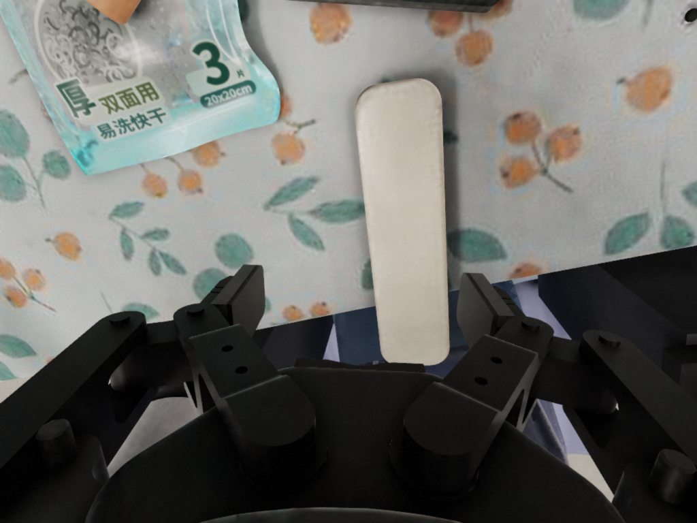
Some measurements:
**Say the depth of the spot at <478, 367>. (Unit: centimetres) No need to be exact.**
8 centimetres.

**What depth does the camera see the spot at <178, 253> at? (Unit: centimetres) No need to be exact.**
30 centimetres.

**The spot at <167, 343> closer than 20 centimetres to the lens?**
Yep.

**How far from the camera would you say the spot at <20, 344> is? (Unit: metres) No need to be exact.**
0.36 metres.

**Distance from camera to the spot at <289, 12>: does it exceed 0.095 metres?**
Yep.

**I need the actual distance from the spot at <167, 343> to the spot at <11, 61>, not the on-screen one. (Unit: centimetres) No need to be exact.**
29 centimetres.

